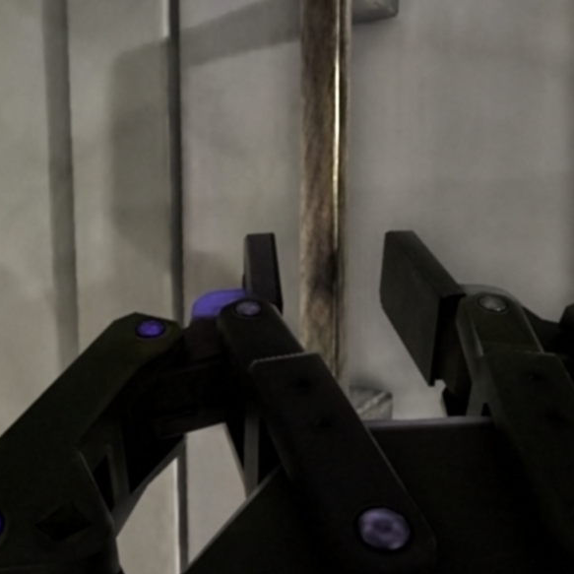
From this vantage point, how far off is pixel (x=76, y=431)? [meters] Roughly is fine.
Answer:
Estimated at 0.09 meters.
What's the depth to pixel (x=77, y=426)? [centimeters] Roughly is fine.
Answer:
Estimated at 9 centimeters.
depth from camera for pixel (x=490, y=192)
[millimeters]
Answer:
That's 182 millimeters.
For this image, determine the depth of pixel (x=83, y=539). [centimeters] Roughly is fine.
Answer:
I'd say 8 centimeters.
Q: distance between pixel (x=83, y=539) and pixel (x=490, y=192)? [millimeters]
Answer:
~143 millimeters
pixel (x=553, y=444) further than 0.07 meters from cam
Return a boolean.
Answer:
true
